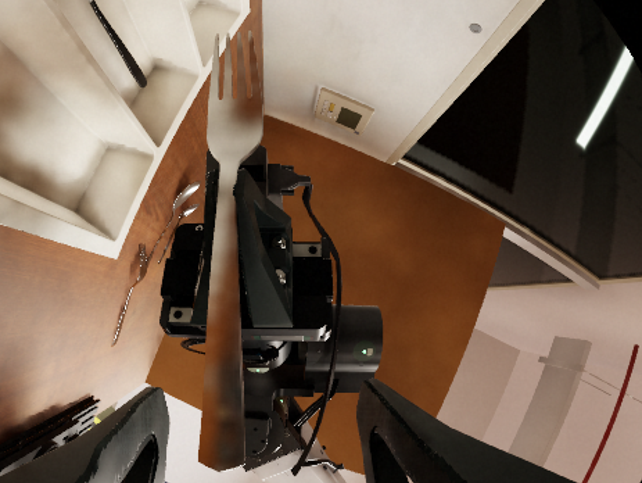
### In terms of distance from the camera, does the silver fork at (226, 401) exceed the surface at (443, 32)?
nope

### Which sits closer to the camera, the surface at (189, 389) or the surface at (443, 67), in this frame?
the surface at (443, 67)

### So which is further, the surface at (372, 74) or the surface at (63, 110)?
the surface at (372, 74)

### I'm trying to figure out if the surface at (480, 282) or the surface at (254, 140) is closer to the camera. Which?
the surface at (254, 140)

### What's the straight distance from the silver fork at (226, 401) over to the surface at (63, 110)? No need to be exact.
0.25m

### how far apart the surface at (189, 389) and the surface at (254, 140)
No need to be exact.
0.86m

